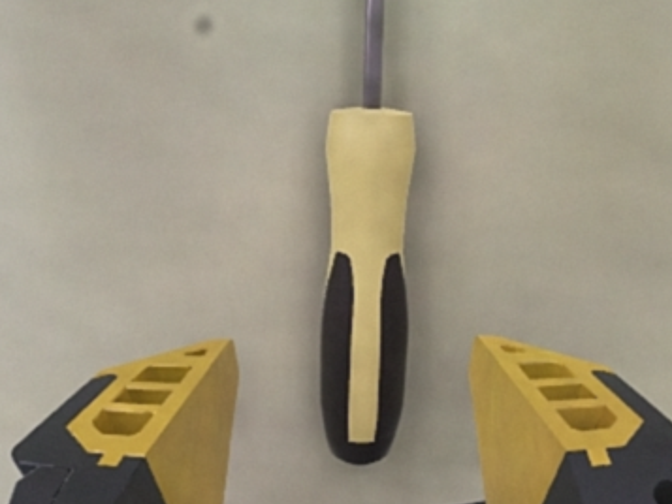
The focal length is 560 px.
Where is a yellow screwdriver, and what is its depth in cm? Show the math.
Position in the image: (354, 296)
Opposite edges: (325, 144), (415, 147)
Span in the image = √((415 − 325)² + (147 − 144)²) = 90 px
Actual span ≈ 2.3 cm
Depth = focal length × actual span / span in the image = 560 × 2.3 / 90 = 14.3 cm
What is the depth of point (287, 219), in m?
0.164
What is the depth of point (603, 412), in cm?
10.0
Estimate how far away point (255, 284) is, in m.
0.172
